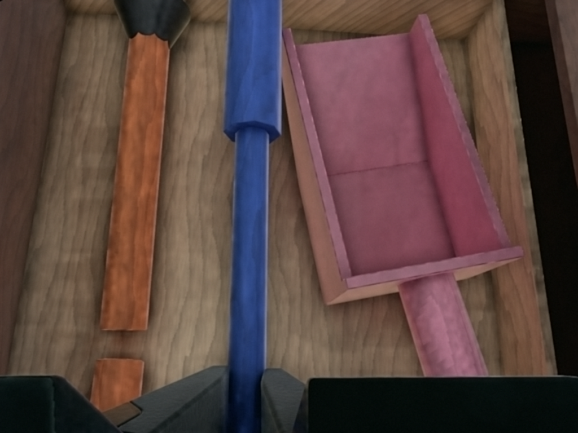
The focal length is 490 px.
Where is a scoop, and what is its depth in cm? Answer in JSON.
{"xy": [418, 184], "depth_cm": 16.3}
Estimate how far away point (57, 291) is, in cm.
14.5
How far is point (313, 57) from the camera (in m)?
0.160
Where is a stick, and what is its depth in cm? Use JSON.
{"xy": [135, 165], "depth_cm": 14.3}
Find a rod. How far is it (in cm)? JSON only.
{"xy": [254, 125], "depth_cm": 12.2}
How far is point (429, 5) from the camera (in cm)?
16.8
